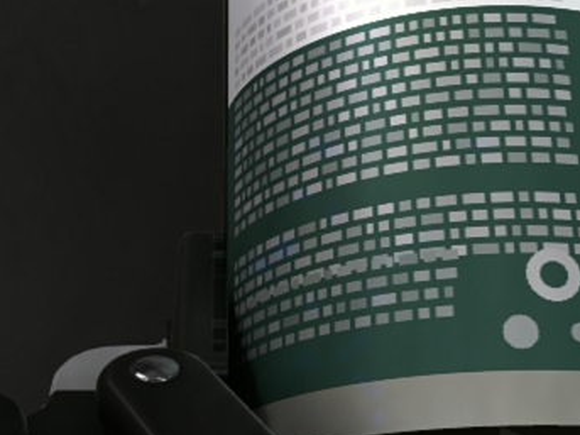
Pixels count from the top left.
Prompt: is the camera less than 50 centimeters away from the point at (95,99)
Return JSON.
Response: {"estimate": true}

Prompt: Of the two, the point at (278,203) and the point at (88,283), which one is farther back? Return JSON.
Response: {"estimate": "point at (88,283)"}

Prompt: For this image, determine the depth of the point at (416,58). Answer in centimetres. Return JSON.
Response: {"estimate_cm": 13.3}

Prompt: What's the z-distance of the point at (301,38) from the camera, in centimetres? Return JSON.
Response: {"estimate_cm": 14.1}

Prompt: Guess how far the point at (465,85) is from the lens. Answer in centimetres. Return JSON.
Response: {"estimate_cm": 13.0}

Prompt: What distance is the point at (246,217) from the camera at, in centimetres? Return JSON.
Response: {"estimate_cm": 14.2}

